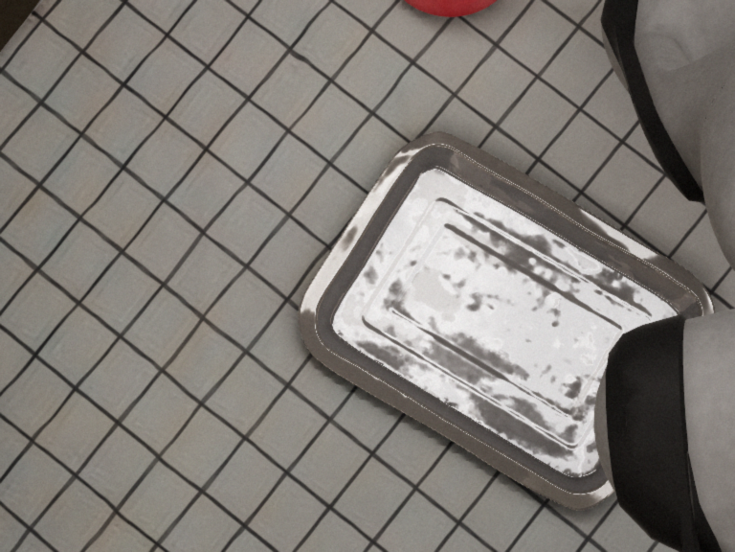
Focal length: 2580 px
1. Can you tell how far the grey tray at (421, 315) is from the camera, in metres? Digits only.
1.81
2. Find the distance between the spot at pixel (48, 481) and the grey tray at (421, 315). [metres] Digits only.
0.29
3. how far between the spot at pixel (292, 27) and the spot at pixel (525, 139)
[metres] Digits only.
0.19
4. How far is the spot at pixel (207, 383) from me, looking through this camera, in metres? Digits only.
1.81
